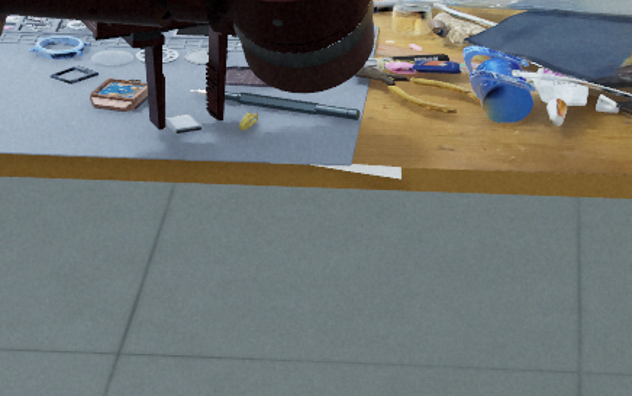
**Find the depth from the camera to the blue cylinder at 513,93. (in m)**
approximately 2.22 metres

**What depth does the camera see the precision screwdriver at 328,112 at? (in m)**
approximately 2.23 metres

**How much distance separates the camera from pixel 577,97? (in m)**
approximately 2.22 metres

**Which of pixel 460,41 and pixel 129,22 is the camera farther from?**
pixel 460,41

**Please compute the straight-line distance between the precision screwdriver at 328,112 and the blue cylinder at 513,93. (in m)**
approximately 0.15 metres

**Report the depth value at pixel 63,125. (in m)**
approximately 2.22 metres

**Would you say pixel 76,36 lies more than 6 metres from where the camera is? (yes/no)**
no

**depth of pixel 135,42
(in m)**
approximately 2.14 metres

